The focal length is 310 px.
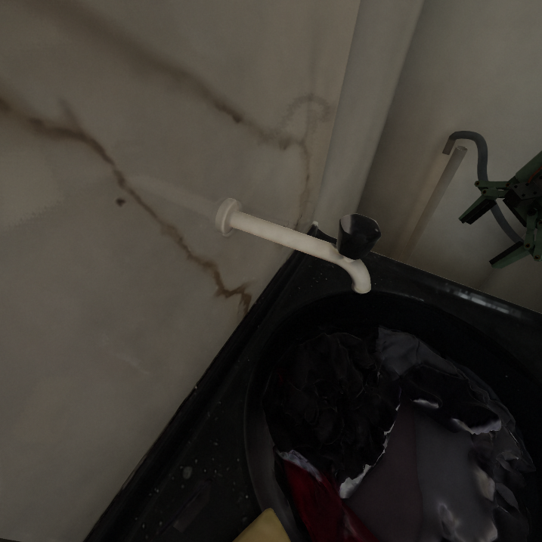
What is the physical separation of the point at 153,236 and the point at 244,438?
1.038 ft

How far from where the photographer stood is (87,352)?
20.6 cm

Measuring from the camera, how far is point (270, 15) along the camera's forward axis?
245 millimetres

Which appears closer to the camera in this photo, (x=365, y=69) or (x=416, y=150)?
(x=365, y=69)

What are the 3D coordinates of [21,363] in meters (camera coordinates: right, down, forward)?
(-0.132, 0.049, 0.164)

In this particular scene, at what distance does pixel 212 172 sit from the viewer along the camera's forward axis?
0.257 m

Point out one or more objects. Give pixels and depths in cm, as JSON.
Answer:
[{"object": "red garment", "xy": [316, 500], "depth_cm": 41.6}, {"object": "drain pipe", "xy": [454, 165], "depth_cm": 113.8}, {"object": "white tap", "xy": [289, 236], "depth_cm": 28.6}]

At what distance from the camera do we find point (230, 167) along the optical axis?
0.917 feet

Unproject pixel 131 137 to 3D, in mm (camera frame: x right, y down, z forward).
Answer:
(-78, -74, 171)

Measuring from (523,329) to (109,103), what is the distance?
0.710 metres

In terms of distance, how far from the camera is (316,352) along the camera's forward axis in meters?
0.537

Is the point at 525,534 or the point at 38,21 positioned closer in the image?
the point at 38,21

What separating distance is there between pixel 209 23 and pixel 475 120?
125.6 centimetres

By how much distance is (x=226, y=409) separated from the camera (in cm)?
43.3

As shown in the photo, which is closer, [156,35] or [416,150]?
[156,35]

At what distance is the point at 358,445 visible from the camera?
44.5cm

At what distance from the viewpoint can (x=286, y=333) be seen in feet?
1.851

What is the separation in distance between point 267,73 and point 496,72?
1135 millimetres
